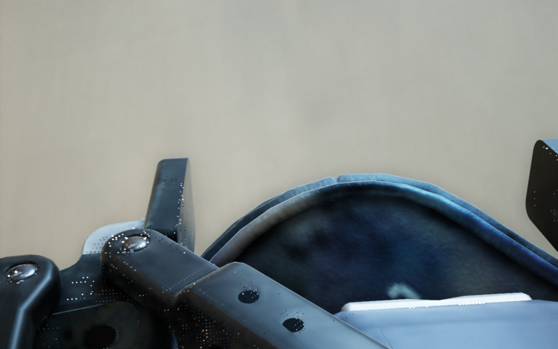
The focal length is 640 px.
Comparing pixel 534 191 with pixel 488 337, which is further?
pixel 534 191

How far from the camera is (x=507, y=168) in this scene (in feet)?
0.661

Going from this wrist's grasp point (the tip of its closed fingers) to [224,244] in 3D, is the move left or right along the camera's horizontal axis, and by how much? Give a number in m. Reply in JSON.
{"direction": "left", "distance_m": 0.032}

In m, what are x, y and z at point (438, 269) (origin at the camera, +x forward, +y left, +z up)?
(0.143, -0.036, -0.021)

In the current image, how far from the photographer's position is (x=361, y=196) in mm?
150

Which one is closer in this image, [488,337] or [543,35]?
[488,337]

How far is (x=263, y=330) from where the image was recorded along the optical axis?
0.084m

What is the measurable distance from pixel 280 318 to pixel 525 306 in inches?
1.56

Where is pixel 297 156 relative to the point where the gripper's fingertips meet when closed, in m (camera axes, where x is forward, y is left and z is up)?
(0.028, 0.014, 0.002)

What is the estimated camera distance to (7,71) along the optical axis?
0.686ft

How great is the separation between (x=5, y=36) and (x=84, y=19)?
0.026 m

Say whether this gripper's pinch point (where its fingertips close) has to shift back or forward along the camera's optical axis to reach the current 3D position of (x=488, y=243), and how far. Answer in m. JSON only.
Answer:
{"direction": "back", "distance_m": 0.029}

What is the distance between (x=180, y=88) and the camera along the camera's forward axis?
209 mm

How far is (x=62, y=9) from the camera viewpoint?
21.9cm

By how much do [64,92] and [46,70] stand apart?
0.011 m

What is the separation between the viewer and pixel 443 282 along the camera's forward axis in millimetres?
142

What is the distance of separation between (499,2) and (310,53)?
0.233ft

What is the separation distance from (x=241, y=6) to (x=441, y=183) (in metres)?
0.091

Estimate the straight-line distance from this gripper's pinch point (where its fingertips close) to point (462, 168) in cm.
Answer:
4.7

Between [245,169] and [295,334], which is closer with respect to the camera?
[295,334]

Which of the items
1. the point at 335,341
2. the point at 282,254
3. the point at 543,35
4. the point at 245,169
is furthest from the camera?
the point at 543,35

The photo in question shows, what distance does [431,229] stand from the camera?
0.146 metres

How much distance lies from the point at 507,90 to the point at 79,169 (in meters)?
0.140

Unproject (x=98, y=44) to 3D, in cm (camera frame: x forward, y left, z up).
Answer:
(21.4, 6.0, 4.3)

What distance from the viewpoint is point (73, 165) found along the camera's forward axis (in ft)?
0.646

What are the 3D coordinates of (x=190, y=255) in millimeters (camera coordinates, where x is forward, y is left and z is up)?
(108, 15, -14)

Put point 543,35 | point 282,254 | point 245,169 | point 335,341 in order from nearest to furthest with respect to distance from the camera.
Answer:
point 335,341, point 282,254, point 245,169, point 543,35
